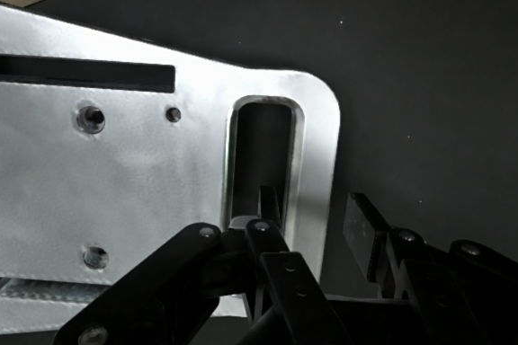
(1) Determine the lateral and vertical displacement of the end effector required to align it with the spot at pixel (479, 234) in the end effector's frame.
Solution: right: 9.5cm and down: 2.4cm
(2) Tell me how much farther the gripper must advance to line up with the spot at pixel (62, 82).
Solution: about 0.6cm
(3) Quick one: fingertip distance to the spot at pixel (388, 55)?
Solution: about 8.3cm
(4) Give the along-axis distance from the fingertip plane to the spot at pixel (479, 234).
Solution: about 2.0cm
